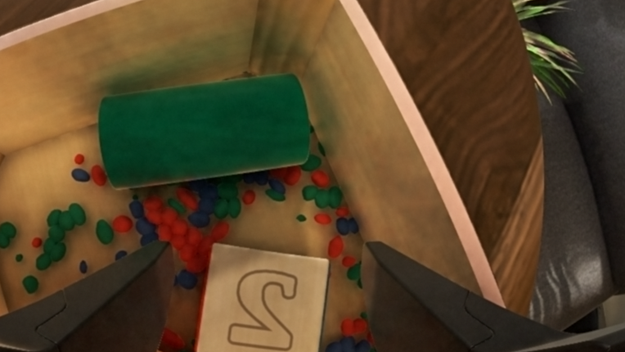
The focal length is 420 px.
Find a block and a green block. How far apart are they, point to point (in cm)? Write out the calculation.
Block: pixel (277, 321), depth ~ 9.5 cm
Green block: pixel (170, 133), depth ~ 11.0 cm
Difference in the image plane ~ 5.5 cm
Depth difference = 11.0 - 9.5 = 1.5 cm
Total distance = sqrt(difference in the image plane**2 + depth difference**2) = sqrt(5.5**2 + 1.5**2) = 5.7 cm
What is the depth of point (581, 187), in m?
0.857
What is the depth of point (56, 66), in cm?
9.8
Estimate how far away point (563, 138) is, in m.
0.895
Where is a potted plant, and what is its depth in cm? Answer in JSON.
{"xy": [546, 41], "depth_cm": 78.0}
